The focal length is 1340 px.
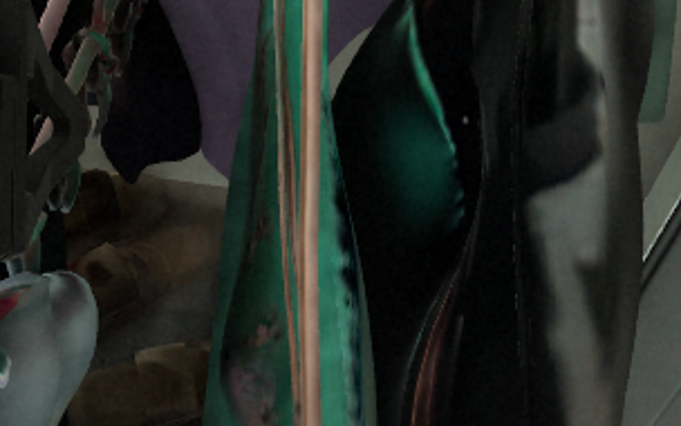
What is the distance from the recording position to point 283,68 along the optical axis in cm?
59.5

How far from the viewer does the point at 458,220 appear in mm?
614

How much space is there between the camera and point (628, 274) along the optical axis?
489 millimetres

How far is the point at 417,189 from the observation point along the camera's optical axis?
0.640 m

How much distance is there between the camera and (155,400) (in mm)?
1492

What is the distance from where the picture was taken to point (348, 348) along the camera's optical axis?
0.513 m

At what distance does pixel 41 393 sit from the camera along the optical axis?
526 millimetres

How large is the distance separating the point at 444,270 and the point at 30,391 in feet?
0.613

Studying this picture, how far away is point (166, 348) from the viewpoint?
1530 mm

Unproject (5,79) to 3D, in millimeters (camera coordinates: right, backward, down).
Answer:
(-82, -325, -33)

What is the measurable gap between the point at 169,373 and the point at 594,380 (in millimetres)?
1078

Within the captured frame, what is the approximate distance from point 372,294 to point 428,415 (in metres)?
0.133

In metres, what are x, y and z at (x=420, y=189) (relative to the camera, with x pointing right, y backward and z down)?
(0.038, -0.639, -0.011)

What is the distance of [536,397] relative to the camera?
0.469m

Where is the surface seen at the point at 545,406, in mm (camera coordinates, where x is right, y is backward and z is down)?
(71, -467, 67)

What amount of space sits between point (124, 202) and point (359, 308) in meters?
1.174

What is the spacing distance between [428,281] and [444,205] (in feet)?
0.149
